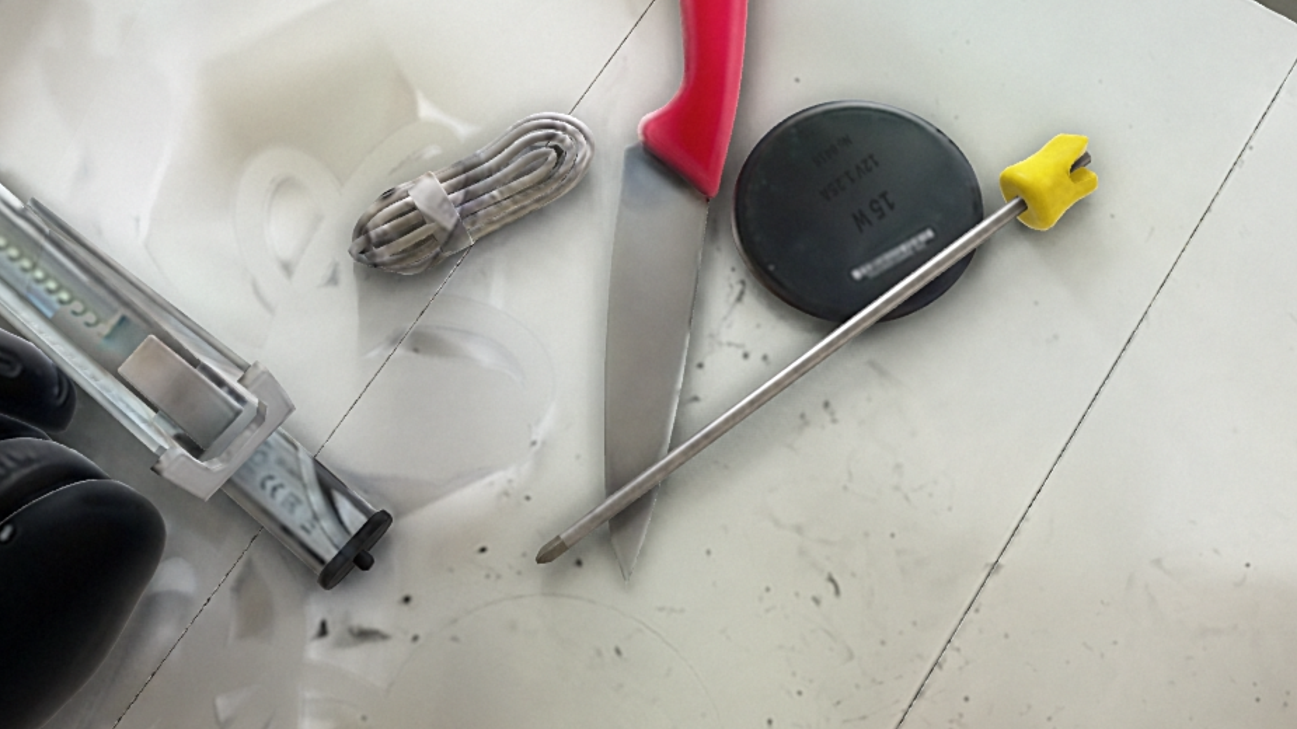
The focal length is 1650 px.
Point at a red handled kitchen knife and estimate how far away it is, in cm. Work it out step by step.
Position in the image: (677, 185)
Edge pixels: (624, 159), (720, 178)
Span in pixels = √((720 - 624)² + (178 - 159)²) = 98 px
Actual span ≈ 3.6 cm
Depth = focal length · actual span / span in pixels = 1650 · 3.6 / 98 = 60.6 cm
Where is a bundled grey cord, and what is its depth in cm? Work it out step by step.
Position in the image: (474, 195)
Edge pixels: (352, 259), (591, 133)
Span in pixels = √((591 - 352)² + (259 - 133)²) = 270 px
Actual span ≈ 9.5 cm
Depth = focal length · actual span / span in pixels = 1650 · 9.5 / 270 = 58.1 cm
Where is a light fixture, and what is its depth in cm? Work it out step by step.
Position in the image: (212, 389)
Edge pixels: (110, 413), (183, 313)
Span in pixels = √((183 - 110)² + (413 - 313)²) = 124 px
Actual span ≈ 3.8 cm
Depth = focal length · actual span / span in pixels = 1650 · 3.8 / 124 = 50.6 cm
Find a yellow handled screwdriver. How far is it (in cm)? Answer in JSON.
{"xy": [1041, 182], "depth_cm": 55.7}
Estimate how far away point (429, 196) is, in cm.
56.5
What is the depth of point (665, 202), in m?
0.577
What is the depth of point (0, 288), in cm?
55.6
